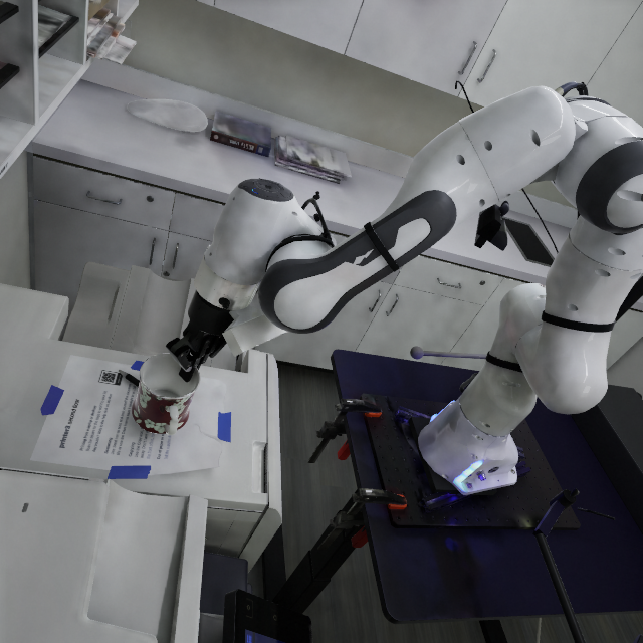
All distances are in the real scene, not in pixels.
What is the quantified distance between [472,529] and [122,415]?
0.693 metres

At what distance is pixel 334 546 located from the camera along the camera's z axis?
1239 mm

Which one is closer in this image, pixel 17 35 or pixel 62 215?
pixel 17 35

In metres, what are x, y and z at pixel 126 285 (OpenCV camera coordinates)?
(-0.417, -0.076, 1.084)

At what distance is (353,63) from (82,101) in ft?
3.454

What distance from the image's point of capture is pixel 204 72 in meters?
2.040

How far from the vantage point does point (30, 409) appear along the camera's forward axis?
2.628ft

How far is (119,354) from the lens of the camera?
0.938m

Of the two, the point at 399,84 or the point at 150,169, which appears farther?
the point at 399,84

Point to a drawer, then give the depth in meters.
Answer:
(450,281), 2.111 meters

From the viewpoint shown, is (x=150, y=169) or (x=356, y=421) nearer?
(x=356, y=421)

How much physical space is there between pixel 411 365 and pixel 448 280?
906 mm

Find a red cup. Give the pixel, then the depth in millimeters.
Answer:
[162, 410], 780 millimeters

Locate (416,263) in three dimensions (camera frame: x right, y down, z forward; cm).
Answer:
(37.9, -23.1, 203.0)

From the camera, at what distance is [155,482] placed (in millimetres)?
787

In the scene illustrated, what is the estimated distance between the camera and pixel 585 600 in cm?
96.9

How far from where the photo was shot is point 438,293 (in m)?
2.151

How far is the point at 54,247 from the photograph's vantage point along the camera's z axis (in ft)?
6.041

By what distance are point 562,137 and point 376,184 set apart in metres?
1.732
